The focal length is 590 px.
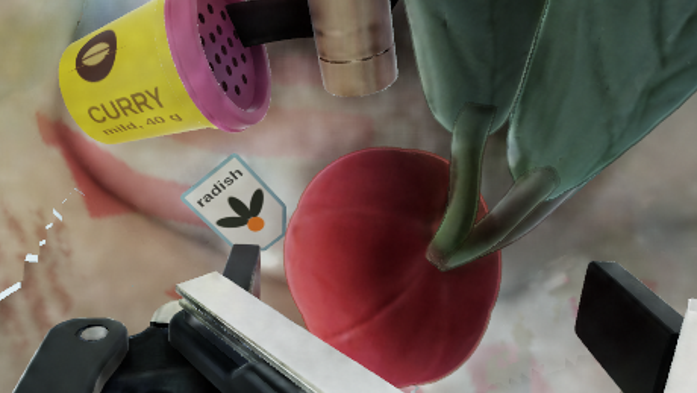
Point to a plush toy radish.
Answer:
(420,229)

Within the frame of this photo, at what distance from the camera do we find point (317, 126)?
0.229 metres

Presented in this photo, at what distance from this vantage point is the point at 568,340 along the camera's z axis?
0.817ft

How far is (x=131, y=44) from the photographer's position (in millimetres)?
169

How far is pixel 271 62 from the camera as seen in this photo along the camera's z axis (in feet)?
0.702

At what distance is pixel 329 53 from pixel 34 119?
0.114 m

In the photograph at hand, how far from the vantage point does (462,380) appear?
0.853 ft

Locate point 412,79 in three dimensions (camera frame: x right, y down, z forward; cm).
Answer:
(2.3, -4.3, 21.9)

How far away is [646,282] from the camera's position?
240mm

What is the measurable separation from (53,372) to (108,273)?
134 mm

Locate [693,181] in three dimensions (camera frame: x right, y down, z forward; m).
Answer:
(0.135, -0.006, 0.245)

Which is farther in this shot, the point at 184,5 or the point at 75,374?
the point at 184,5

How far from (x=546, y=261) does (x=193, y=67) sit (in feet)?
0.586

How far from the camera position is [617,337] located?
14.4 cm

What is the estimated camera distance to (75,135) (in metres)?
0.229

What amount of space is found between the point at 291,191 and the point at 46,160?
96mm

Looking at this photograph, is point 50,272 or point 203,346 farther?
point 50,272

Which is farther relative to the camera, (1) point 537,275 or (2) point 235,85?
(1) point 537,275
